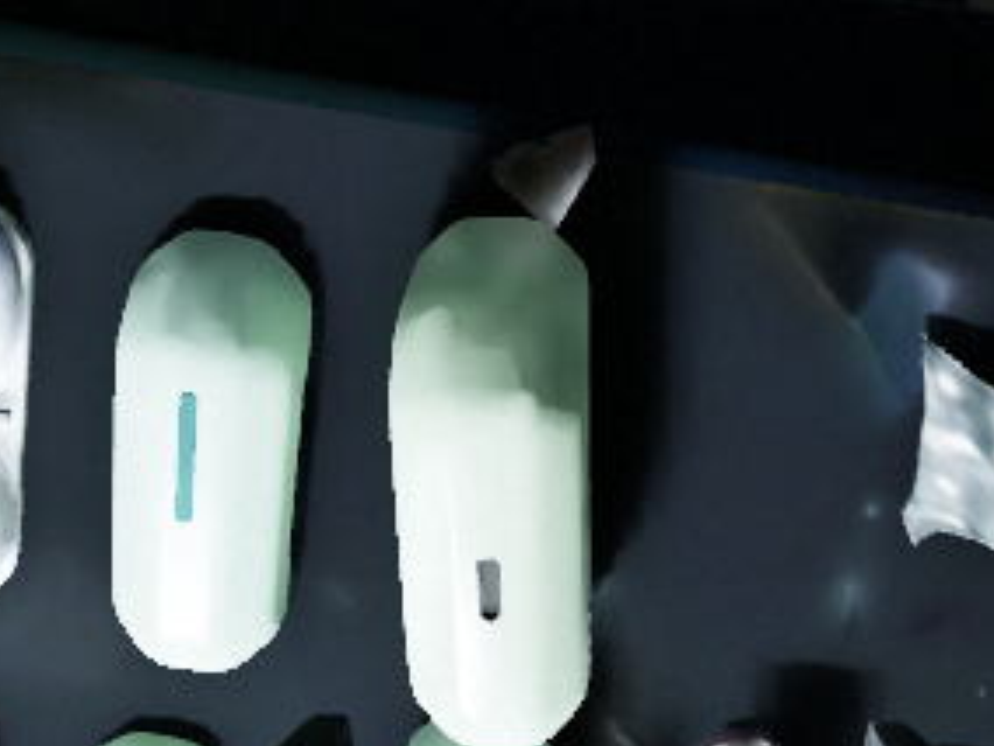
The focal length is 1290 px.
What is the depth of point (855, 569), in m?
0.167
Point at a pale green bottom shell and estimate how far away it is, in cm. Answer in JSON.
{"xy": [470, 562], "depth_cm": 13.1}
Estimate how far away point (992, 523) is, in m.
0.156
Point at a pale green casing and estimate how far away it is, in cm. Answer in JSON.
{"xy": [187, 401], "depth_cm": 14.0}
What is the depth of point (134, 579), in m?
0.152
